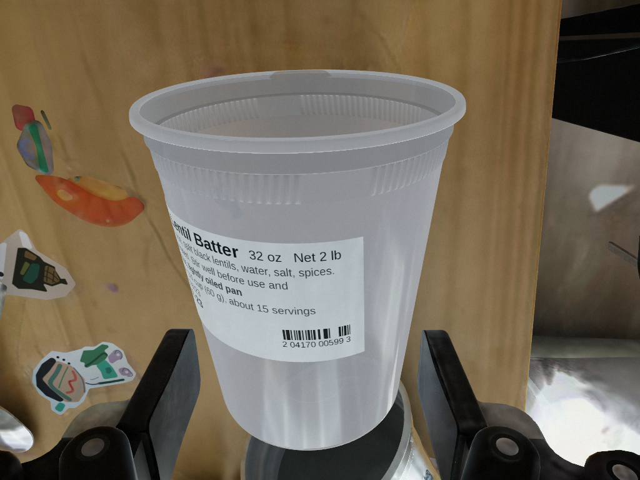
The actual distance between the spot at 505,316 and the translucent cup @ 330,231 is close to 17.7 centimeters.
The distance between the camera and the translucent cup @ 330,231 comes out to 13.7 centimeters.
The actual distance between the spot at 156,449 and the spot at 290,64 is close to 17.4 centimeters.
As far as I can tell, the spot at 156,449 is 10.1 centimeters from the camera.
